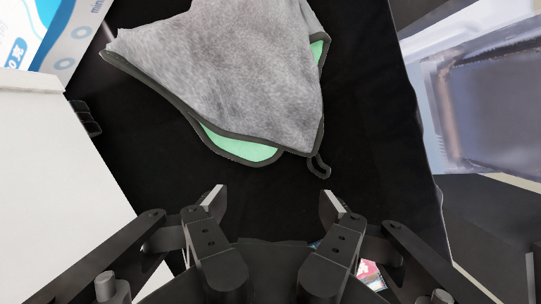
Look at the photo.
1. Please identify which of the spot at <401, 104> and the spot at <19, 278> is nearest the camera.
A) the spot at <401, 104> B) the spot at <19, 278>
B) the spot at <19, 278>
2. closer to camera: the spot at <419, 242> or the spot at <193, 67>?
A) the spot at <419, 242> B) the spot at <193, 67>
A) the spot at <419, 242>
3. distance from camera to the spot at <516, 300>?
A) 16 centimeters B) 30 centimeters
B) 30 centimeters
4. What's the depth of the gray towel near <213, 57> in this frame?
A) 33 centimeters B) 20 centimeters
B) 20 centimeters
